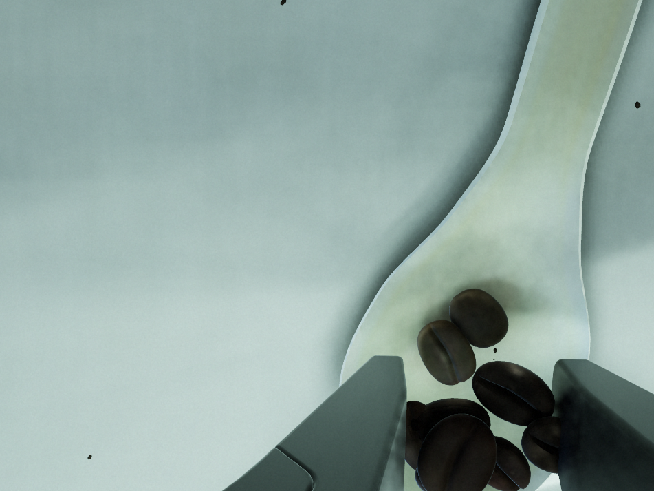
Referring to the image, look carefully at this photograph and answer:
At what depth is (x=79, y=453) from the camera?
0.141 metres

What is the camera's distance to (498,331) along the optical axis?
0.405 feet

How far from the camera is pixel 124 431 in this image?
0.458 ft

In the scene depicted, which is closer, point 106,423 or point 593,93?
point 593,93

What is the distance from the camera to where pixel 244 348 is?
13.5cm

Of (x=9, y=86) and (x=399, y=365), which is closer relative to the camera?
(x=399, y=365)

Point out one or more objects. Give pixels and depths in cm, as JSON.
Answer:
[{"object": "coffee bean", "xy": [462, 477], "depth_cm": 10.2}, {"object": "dark bean", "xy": [476, 305], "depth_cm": 12.3}]

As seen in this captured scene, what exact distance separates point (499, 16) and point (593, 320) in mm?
50

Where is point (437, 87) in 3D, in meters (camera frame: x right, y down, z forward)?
(0.017, -0.024, 0.125)

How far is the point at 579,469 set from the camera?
0.309 ft

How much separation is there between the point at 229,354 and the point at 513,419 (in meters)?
0.051

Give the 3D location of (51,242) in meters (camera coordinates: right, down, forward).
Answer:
(-0.044, -0.001, 0.133)

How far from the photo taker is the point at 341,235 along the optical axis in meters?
0.130

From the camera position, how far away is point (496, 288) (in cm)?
12.6

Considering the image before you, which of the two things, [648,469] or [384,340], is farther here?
[384,340]

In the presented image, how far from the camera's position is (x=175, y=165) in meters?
0.129
